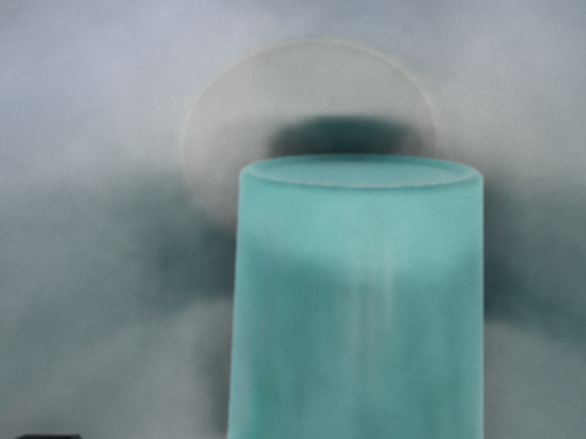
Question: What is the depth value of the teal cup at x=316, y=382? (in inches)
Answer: 3.2in

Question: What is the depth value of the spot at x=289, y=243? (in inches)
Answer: 3.2in

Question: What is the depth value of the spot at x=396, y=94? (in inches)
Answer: 4.2in

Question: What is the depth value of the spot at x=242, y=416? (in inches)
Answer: 3.7in

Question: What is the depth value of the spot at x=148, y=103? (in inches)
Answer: 4.0in

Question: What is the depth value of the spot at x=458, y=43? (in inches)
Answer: 3.7in

